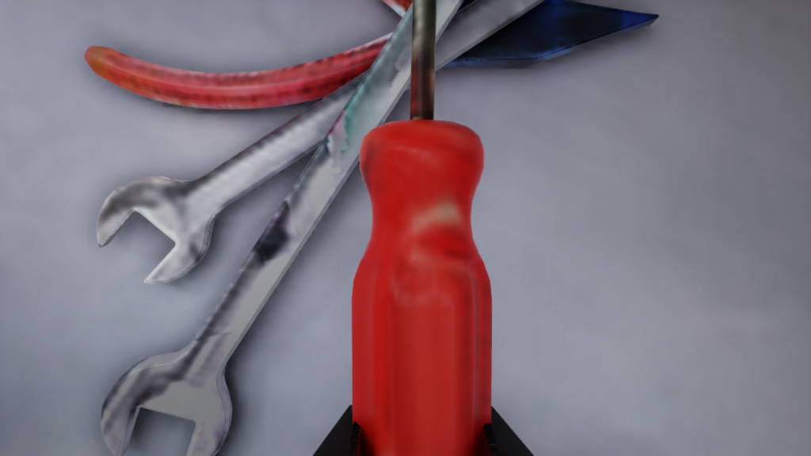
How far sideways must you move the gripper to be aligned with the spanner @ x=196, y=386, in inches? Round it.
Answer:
Probably 2 inches left.
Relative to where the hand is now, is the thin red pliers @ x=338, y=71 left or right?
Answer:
Left, as far as I can tell.
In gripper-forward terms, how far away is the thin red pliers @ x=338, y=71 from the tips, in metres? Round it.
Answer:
The thin red pliers @ x=338, y=71 is 0.07 metres ahead.
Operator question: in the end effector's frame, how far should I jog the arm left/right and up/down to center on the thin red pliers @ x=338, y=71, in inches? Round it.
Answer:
Go 1 inch left and 2 inches up.
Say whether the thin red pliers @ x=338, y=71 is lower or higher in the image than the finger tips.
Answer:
In the image, the thin red pliers @ x=338, y=71 appears higher than the finger tips.
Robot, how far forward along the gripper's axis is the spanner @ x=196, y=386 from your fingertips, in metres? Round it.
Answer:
Looks like 0.04 metres.
